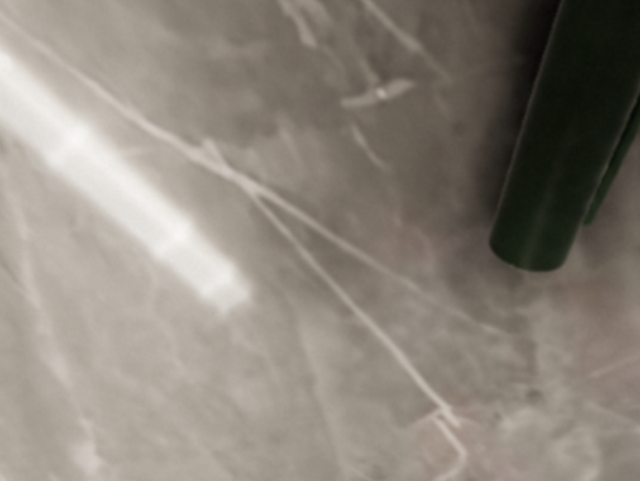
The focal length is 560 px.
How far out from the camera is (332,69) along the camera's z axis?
89 mm

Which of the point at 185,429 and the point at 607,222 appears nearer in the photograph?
the point at 607,222

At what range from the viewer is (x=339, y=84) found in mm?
91

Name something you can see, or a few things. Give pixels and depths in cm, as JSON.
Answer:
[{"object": "green pen cap", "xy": [577, 93], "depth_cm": 8.1}]

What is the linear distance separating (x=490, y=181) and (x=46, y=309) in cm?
9.5

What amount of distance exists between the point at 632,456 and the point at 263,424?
9.9 cm

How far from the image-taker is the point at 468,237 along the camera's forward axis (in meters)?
0.11

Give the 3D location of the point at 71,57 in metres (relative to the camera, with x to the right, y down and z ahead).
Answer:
(-0.040, -0.029, 0.085)

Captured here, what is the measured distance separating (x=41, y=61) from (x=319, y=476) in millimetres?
131

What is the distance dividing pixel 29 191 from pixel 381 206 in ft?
0.22

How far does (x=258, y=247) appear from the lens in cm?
11.0

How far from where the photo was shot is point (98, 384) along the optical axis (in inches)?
5.23

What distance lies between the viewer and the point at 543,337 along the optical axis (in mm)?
129

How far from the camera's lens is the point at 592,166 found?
0.287ft

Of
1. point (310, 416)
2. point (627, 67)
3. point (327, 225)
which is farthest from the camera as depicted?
point (310, 416)

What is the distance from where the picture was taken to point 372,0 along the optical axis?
0.273 ft

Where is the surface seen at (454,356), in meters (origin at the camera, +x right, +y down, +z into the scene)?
(0.030, 0.026, 0.132)

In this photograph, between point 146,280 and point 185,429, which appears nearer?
point 146,280
